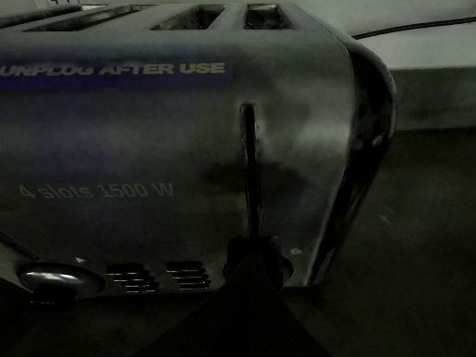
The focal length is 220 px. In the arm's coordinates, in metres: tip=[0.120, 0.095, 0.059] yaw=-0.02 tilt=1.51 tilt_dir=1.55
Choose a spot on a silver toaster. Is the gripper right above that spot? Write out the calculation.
Silver toaster: pixel (39, 124)
Going straight down, the gripper lands at: (253, 263)
Offset right in the picture ≈ -0.077 m
Offset up in the picture ≈ 0.016 m
Picture right, in the arm's axes = (cos(yaw), sin(yaw)) = (cos(-0.02), sin(-0.02)) = (1.000, -0.020)
Picture up, in the arm's axes = (-sin(yaw), cos(yaw)) = (0.020, 1.000)
Move = offset right × picture right + offset up × picture up = -0.077 × (1.000, -0.020) + 0.016 × (0.020, 1.000) = (-0.077, 0.018) m
Goal = tip + move = (0.120, 0.095) + (-0.077, 0.018) = (0.043, 0.113) m
Distance to move = √((-0.077)² + 0.018²) = 0.079 m
Lined up (within 0.02 m)? 0.079 ≥ 0.02, so no
